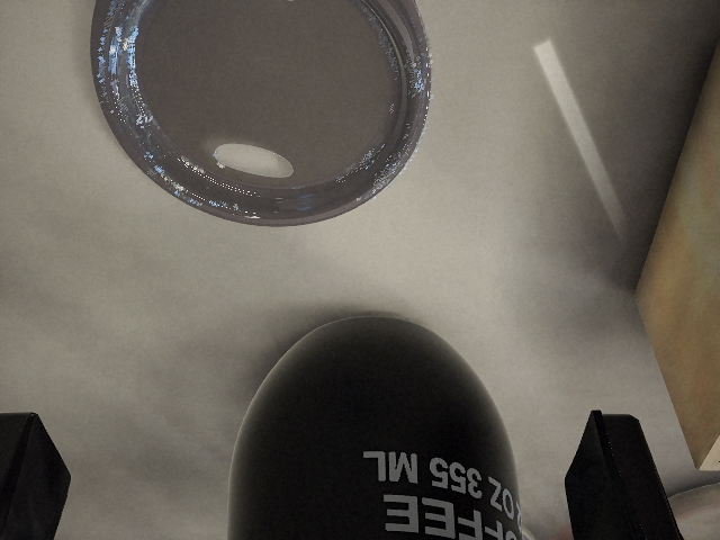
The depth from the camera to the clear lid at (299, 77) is 166mm.
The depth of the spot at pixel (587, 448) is 110mm.
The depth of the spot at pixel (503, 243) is 214mm.
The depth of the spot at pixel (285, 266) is 220mm.
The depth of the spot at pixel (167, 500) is 325mm.
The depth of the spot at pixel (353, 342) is 211mm.
